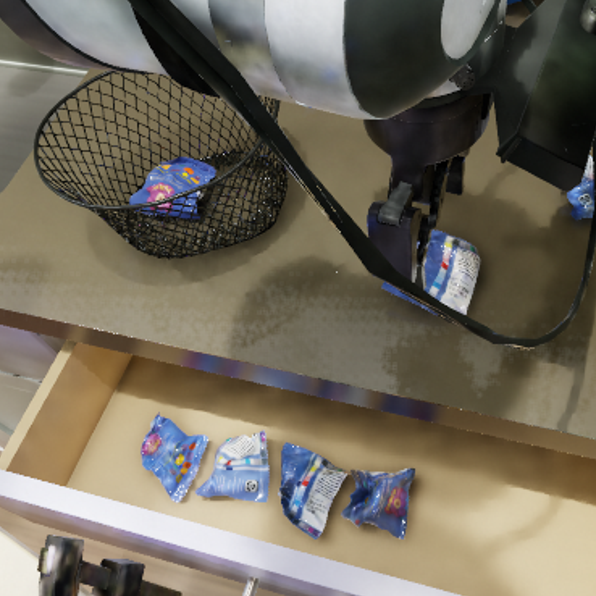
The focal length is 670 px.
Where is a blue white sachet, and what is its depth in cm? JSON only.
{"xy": [322, 483], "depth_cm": 63.2}
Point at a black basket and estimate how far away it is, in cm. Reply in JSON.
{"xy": [99, 209], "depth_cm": 48.0}
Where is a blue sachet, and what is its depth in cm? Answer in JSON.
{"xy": [388, 509], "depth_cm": 61.7}
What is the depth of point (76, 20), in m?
0.228
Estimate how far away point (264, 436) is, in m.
0.662
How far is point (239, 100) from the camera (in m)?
0.215
